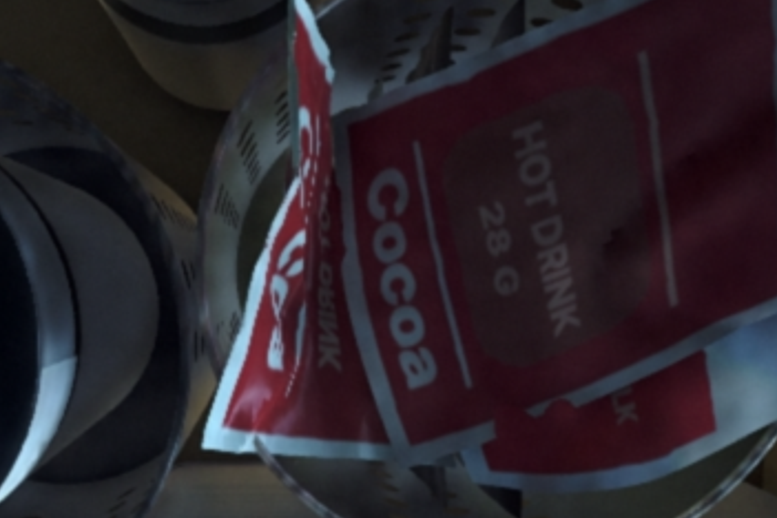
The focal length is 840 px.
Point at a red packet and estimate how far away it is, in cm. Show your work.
Location: (552, 167)
Opposite edges: (538, 27), (681, 360)
Size in pixels = √((681 − 538)² + (360 − 27)²) = 362 px
Real size ≈ 6.7 cm
Distance = focal length × real size / size in pixels = 840 × 6.7 / 362 = 15.5 cm
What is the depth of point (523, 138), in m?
0.156
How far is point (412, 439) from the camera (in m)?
0.171
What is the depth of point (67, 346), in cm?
16.2
